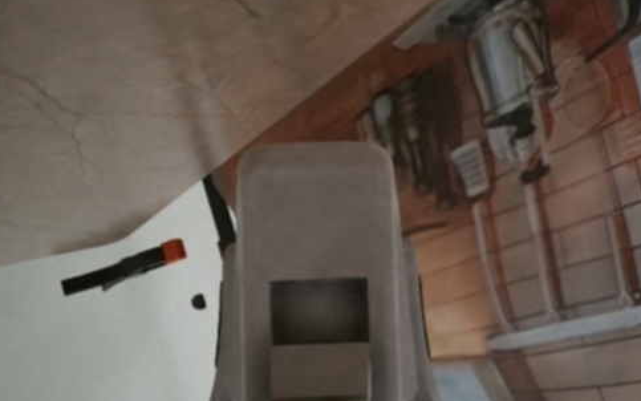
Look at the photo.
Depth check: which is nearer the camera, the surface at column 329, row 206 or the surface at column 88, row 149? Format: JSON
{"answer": "surface at column 329, row 206"}
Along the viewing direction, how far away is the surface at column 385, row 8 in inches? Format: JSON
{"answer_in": 17.2}
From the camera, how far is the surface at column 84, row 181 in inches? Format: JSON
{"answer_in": 23.0}
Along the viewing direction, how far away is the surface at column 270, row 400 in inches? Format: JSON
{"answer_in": 7.2}
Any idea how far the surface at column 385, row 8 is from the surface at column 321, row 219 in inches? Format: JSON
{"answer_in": 10.6}
